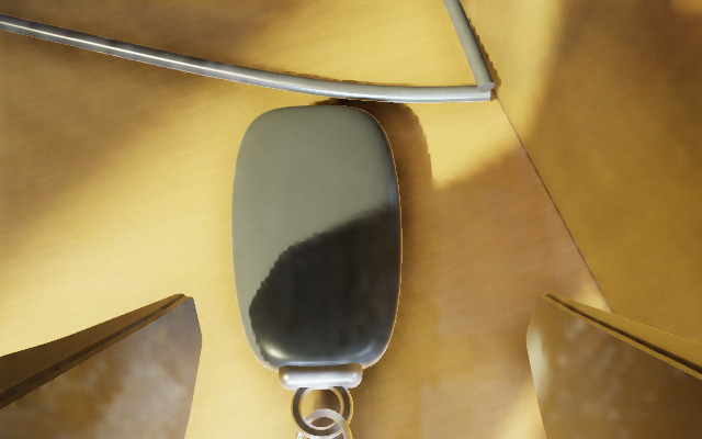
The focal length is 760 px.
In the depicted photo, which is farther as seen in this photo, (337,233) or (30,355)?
(337,233)

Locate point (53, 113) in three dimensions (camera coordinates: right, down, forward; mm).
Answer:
(-65, -23, 164)

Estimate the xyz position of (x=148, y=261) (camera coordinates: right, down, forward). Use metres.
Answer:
(-0.041, 0.008, 0.152)

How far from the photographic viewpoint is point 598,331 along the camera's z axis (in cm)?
8.9

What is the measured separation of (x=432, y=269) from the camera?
152mm

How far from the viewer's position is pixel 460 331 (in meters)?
0.147

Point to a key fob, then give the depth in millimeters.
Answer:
(330, 286), 136 millimeters

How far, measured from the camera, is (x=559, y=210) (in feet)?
0.516

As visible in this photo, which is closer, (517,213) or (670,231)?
(670,231)

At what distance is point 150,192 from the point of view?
0.158 metres

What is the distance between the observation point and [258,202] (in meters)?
0.143

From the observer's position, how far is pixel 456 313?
149 mm

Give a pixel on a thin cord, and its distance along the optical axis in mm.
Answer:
(299,87), 163 mm

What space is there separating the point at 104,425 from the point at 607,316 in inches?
2.36

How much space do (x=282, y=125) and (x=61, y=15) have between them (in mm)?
65

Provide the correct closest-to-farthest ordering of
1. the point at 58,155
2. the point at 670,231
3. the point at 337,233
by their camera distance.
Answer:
the point at 670,231
the point at 337,233
the point at 58,155

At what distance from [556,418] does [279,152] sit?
7.2 centimetres

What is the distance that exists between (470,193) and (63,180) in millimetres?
85

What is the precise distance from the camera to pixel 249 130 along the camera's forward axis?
15.1 cm
